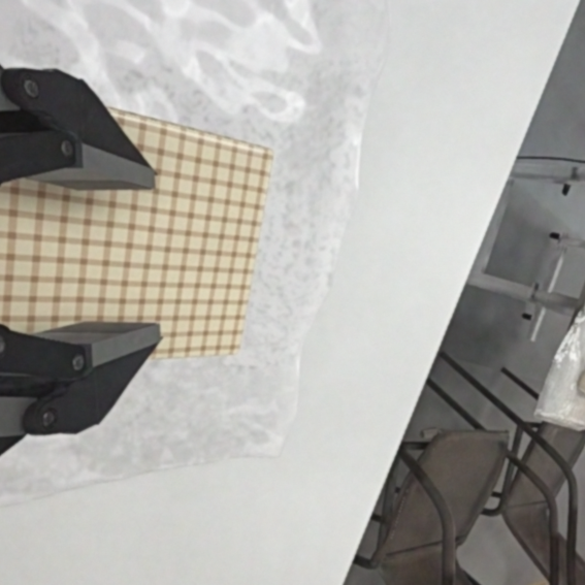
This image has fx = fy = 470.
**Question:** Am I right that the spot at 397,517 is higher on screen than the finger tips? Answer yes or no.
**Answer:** No

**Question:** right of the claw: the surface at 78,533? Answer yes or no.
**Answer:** No

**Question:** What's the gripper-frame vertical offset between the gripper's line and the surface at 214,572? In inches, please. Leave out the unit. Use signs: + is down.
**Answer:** +8.2

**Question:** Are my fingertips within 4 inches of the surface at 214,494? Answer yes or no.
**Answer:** No

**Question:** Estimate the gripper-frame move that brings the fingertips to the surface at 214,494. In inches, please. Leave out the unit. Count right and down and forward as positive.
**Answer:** -0.8, +5.8, +4.9

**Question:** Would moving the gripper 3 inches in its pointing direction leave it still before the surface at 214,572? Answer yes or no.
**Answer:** Yes

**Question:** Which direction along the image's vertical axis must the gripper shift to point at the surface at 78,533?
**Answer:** down

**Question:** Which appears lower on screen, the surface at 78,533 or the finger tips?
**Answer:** The surface at 78,533

